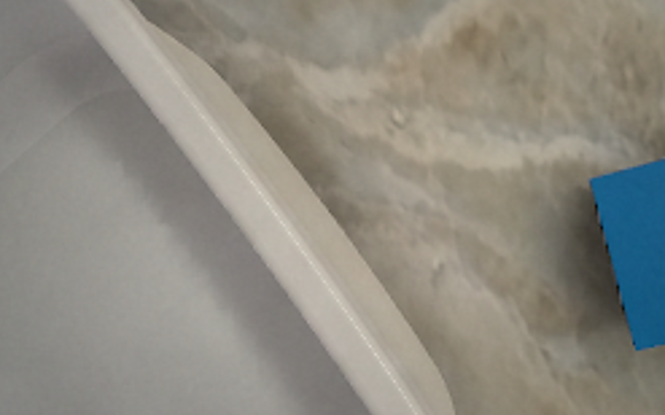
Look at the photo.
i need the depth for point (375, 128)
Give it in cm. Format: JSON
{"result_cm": 16.4}
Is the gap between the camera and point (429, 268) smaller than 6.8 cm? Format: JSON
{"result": false}
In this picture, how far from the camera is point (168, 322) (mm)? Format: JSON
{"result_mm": 178}
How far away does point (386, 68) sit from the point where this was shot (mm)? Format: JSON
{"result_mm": 163}
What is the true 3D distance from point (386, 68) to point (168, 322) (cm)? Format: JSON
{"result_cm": 7.6}
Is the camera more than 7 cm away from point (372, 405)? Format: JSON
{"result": true}
